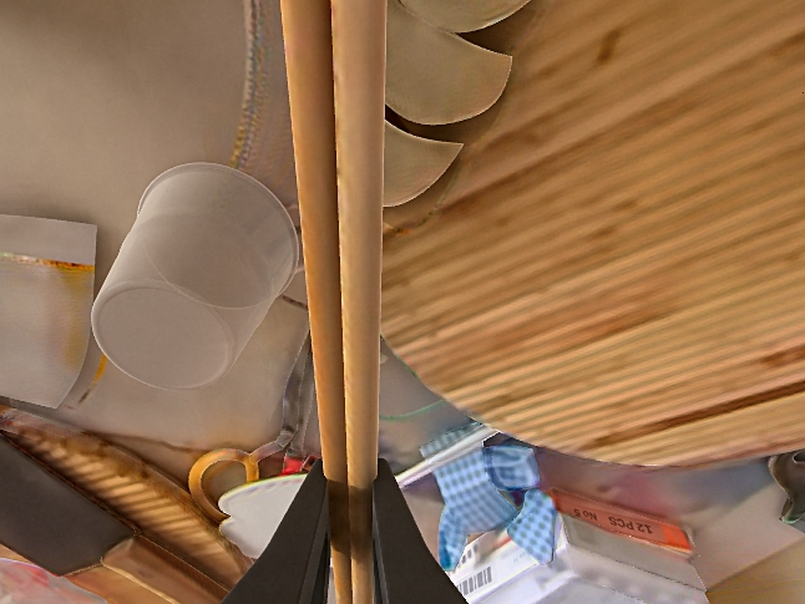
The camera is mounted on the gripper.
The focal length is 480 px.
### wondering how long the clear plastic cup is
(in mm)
95

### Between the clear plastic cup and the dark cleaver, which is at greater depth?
dark cleaver

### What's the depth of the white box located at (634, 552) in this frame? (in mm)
323

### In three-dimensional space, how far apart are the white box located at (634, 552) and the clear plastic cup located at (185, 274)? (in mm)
332

